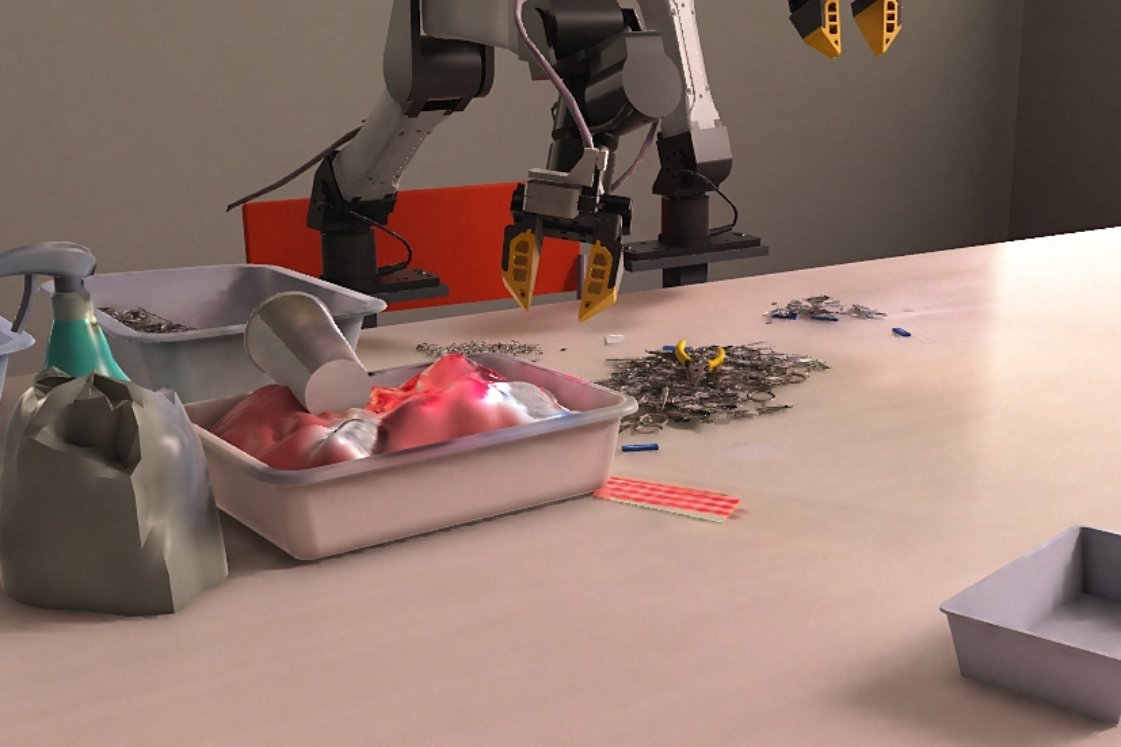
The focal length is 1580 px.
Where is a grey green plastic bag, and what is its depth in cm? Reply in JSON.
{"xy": [77, 487], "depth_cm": 95.6}
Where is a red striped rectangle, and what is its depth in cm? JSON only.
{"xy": [677, 496], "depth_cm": 117.6}
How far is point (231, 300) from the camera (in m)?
1.609
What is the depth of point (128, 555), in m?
0.967
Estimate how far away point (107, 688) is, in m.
0.882
